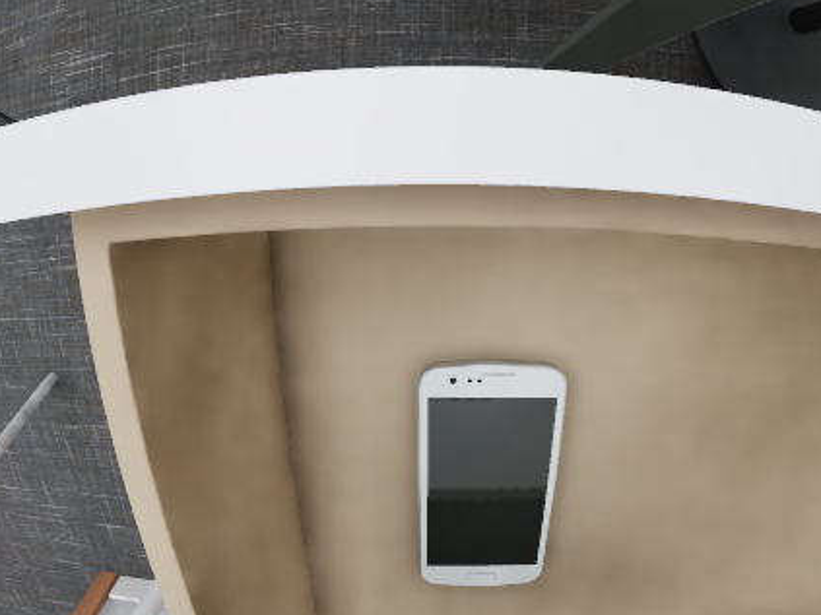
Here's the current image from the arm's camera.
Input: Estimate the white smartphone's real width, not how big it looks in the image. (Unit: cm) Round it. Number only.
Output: 7
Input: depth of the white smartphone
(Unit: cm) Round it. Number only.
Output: 26
